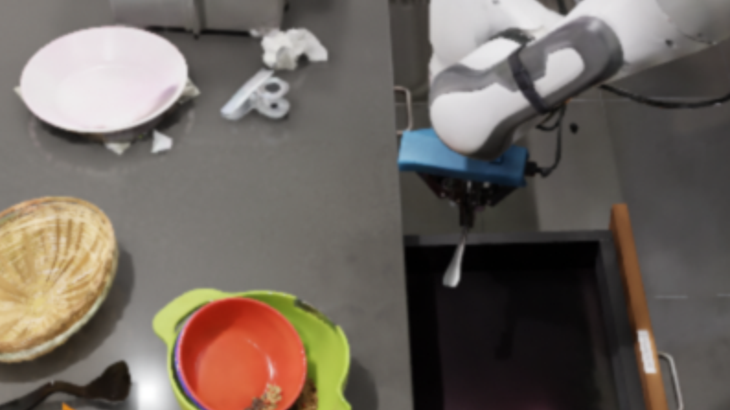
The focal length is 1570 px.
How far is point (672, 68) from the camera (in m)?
3.581
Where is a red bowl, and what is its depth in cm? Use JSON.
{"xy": [228, 352], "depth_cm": 168.3}
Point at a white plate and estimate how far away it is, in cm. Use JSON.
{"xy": [127, 87], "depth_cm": 204.4}
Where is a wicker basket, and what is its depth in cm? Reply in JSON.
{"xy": [8, 313], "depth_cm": 175.8}
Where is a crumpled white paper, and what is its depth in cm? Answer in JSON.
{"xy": [287, 56], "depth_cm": 207.8}
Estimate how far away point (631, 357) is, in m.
1.856
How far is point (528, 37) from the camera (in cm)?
153.3
